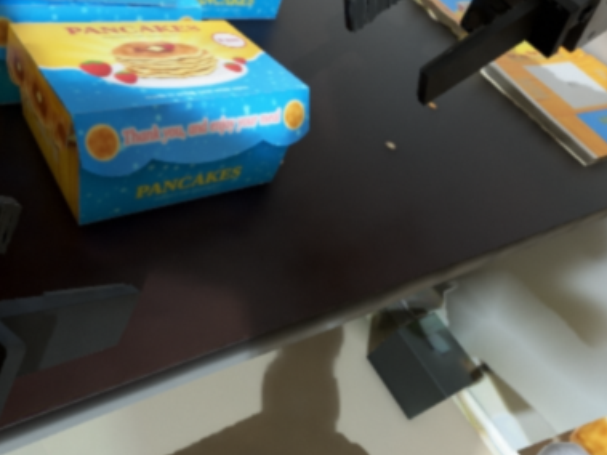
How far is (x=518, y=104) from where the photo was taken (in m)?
0.668

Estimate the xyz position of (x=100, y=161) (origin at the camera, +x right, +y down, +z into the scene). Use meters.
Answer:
(-0.114, -0.035, 0.244)

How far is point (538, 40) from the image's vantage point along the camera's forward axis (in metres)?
0.339

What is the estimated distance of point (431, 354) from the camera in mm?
1049

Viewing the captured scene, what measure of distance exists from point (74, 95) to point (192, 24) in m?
0.150

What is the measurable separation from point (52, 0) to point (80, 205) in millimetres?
148

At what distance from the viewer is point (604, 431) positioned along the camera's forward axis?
108.0cm

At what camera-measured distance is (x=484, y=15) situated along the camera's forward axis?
1.225 feet

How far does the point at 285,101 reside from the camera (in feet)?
1.059

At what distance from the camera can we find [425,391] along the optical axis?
1030 millimetres

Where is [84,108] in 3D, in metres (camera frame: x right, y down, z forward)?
(-0.118, -0.062, 0.237)

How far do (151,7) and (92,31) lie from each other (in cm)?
6.0

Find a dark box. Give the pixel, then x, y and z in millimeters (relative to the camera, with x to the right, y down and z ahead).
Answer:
[428, 367], at (261, 314, 1021)

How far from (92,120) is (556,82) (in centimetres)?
69.4

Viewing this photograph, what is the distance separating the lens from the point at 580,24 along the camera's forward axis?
0.325 meters
